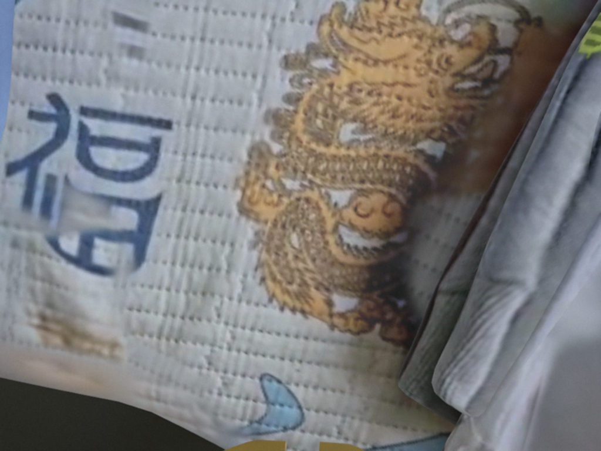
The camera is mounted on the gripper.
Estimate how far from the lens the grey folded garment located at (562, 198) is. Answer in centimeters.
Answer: 25.2 cm
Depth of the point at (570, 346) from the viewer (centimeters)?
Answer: 25.7 cm
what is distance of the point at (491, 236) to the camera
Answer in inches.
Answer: 10.4 in
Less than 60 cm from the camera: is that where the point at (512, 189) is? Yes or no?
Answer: yes
